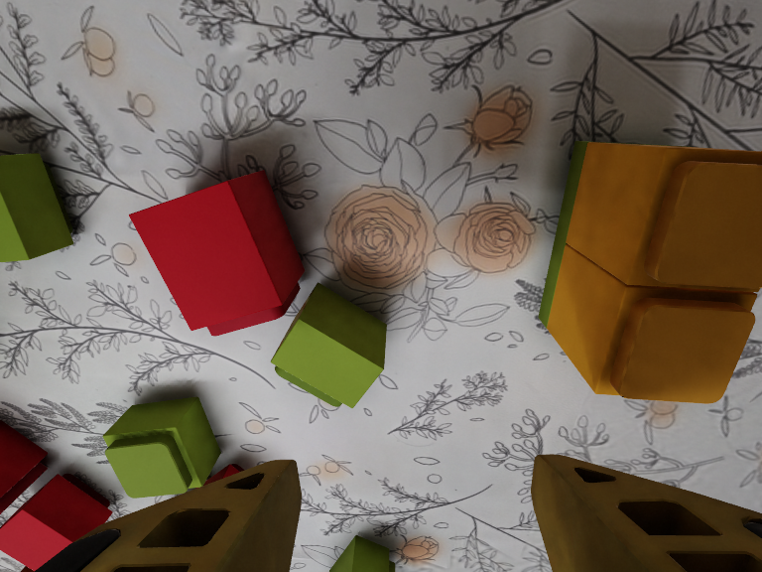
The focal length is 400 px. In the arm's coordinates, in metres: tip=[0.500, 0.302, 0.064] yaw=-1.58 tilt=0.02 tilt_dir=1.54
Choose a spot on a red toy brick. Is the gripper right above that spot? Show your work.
Red toy brick: pixel (230, 265)
Where the gripper would land: (408, 329)
Gap right in the picture: about -0.051 m
Gap up in the picture: about 0.040 m
Picture right, in the arm's axes = (cos(yaw), sin(yaw)) = (cos(-1.58), sin(-1.58)) = (-0.009, -1.000)
Picture up, in the arm's axes = (-sin(yaw), cos(yaw)) = (1.000, -0.009)
Move = gap right * picture right + gap up * picture up = -0.051 * (-0.009, -1.000) + 0.040 * (1.000, -0.009) = (0.040, 0.051) m
Target = tip + move = (0.500, 0.302) + (0.040, 0.051) = (0.540, 0.353) m
Distance to move = sqrt(0.040^2 + 0.051^2) = 0.065 m
Lined up (within 0.02 m)? 0.065 >= 0.02, so no
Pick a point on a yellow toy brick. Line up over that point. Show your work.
Yellow toy brick: pixel (638, 197)
Where the gripper would land: (408, 329)
Gap right in the picture: about 0.054 m
Gap up in the picture: about 0.057 m
Picture right, in the arm's axes = (cos(yaw), sin(yaw)) = (cos(-1.58), sin(-1.58)) = (-0.009, -1.000)
Picture up, in the arm's axes = (-sin(yaw), cos(yaw)) = (1.000, -0.009)
Move = gap right * picture right + gap up * picture up = 0.054 * (-0.009, -1.000) + 0.057 * (1.000, -0.009) = (0.057, -0.055) m
Target = tip + move = (0.500, 0.302) + (0.057, -0.055) = (0.557, 0.247) m
Distance to move = sqrt(0.057^2 + (-0.055)^2) = 0.079 m
Lined up before the move (within 0.02 m)? 0.079 >= 0.02, so no
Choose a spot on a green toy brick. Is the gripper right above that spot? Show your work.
Green toy brick: pixel (178, 452)
Where the gripper would land: (408, 329)
Gap right in the picture: about -0.093 m
Gap up in the picture: about -0.041 m
Picture right, in the arm's axes = (cos(yaw), sin(yaw)) = (cos(-1.58), sin(-1.58)) = (-0.009, -1.000)
Picture up, in the arm's axes = (-sin(yaw), cos(yaw)) = (1.000, -0.009)
Move = gap right * picture right + gap up * picture up = -0.093 * (-0.009, -1.000) + (-0.041) * (1.000, -0.009) = (-0.040, 0.093) m
Target = tip + move = (0.500, 0.302) + (-0.040, 0.093) = (0.460, 0.395) m
Distance to move = sqrt((-0.040)^2 + 0.093^2) = 0.101 m
Lined up (within 0.02 m)? 0.101 >= 0.02, so no
